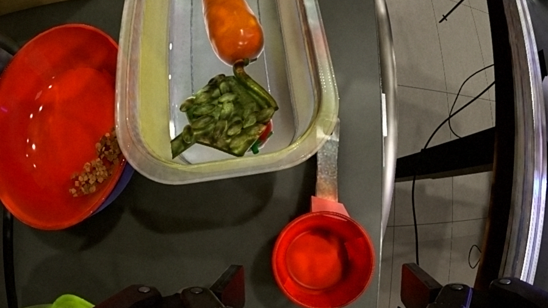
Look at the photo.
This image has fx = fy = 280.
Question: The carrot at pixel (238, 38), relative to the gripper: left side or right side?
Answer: Left

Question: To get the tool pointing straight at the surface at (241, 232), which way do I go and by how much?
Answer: 56 mm left, 13 mm up

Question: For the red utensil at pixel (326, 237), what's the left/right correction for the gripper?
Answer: 4 mm right

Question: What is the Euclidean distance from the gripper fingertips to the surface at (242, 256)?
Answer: 77 mm

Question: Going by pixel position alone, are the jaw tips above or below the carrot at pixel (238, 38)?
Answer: Below

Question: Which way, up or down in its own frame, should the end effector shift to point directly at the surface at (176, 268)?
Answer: Down

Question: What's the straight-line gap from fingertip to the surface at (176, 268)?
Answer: 114 mm

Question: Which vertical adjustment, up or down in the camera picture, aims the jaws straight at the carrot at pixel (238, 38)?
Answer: Up

